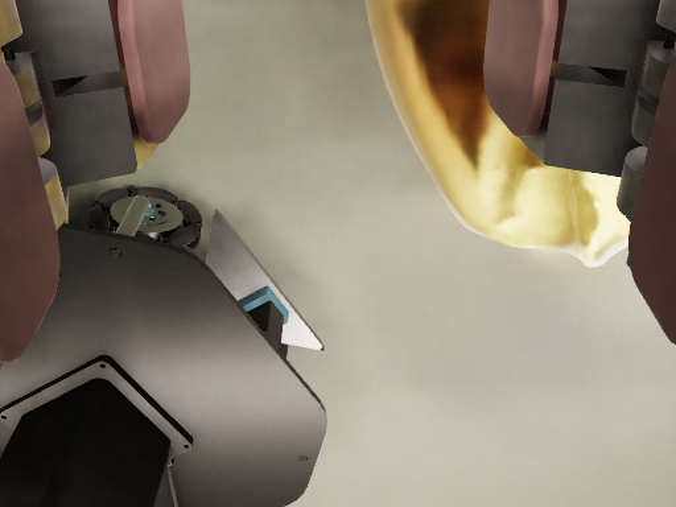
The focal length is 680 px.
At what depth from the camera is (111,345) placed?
80.3 cm

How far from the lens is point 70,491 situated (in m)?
0.685

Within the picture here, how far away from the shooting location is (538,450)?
1.295m

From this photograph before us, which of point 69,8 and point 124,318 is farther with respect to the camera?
point 124,318

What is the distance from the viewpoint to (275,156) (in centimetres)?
96.8

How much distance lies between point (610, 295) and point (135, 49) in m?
1.108

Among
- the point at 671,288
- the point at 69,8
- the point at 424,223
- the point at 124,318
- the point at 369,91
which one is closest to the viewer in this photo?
the point at 671,288

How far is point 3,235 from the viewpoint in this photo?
0.226 ft

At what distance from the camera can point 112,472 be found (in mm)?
751

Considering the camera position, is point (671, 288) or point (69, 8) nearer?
point (671, 288)

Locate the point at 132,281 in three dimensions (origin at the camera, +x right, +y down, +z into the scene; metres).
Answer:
(-0.229, 0.032, 0.756)

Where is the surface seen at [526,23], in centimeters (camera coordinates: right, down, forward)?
(3.2, -3.9, 11.5)

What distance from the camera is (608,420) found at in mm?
1255

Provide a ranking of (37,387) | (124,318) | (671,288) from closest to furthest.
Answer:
(671,288), (124,318), (37,387)

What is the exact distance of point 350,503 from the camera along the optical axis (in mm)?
1368

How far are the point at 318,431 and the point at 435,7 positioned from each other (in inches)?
22.02

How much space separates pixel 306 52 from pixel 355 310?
1.406 ft

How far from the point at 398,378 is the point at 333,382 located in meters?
0.114

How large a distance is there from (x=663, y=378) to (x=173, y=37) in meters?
1.260

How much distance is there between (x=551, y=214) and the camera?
23.95 inches

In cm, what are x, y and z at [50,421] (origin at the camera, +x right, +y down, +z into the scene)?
(-33.3, 19.5, 78.6)

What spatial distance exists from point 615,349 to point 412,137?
28.36 inches

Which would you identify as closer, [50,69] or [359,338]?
[50,69]
